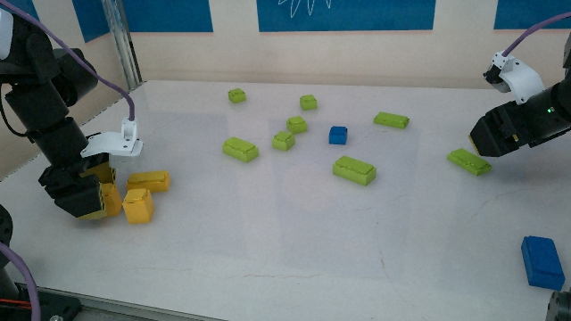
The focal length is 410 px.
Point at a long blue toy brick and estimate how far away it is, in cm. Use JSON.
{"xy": [544, 256], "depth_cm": 47.6}
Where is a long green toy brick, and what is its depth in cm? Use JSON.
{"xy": [239, 149], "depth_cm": 73.9}
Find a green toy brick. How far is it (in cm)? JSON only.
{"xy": [474, 167], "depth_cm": 66.1}
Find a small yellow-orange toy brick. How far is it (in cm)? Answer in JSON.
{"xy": [142, 210], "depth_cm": 60.0}
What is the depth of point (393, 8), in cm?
93.6
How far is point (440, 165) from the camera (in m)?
0.693
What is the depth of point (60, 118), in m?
0.537
